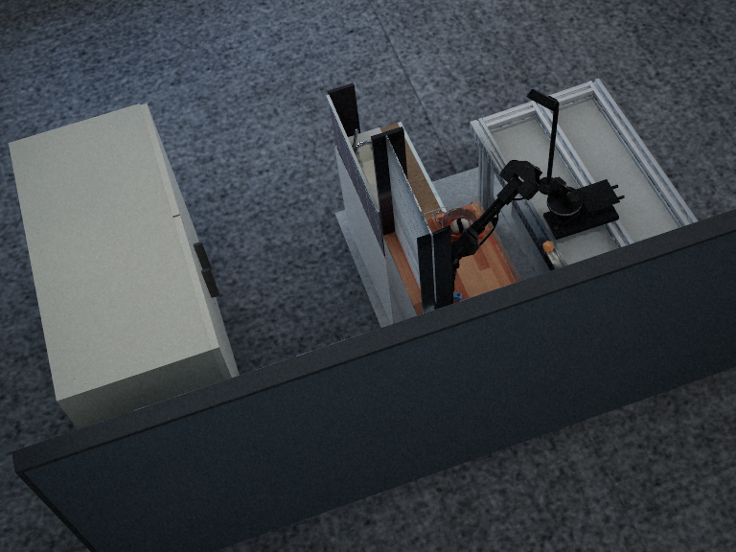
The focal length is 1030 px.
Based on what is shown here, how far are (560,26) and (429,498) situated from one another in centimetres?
203.8

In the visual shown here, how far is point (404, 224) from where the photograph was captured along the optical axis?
9.009 feet

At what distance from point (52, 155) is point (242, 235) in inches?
33.66

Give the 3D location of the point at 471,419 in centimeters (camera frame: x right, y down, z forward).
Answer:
(29.3, 40.3, 291.0)

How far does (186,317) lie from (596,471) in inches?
52.13

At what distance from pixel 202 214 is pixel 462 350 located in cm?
151.6

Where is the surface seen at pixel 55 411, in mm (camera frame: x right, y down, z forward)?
(-1018, 441, 3363)

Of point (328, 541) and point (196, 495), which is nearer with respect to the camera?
point (196, 495)

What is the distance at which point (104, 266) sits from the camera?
2774 mm

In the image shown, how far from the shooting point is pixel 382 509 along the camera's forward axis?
309.3 centimetres

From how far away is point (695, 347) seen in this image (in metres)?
3.022

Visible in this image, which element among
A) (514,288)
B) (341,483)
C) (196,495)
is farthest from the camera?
(341,483)

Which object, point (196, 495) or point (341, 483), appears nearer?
point (196, 495)

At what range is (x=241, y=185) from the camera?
12.510 ft

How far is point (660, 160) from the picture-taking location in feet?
12.201

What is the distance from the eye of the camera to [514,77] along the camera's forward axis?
13.109ft

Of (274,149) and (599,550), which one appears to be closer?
(599,550)

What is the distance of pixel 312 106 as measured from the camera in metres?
3.997

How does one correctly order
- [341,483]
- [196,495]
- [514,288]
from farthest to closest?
[341,483] > [196,495] > [514,288]

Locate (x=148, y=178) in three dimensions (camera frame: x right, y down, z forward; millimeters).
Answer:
(-623, -275, 2929)

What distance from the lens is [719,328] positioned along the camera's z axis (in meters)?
2.967

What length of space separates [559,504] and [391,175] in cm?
112.0

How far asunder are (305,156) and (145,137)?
0.946 m
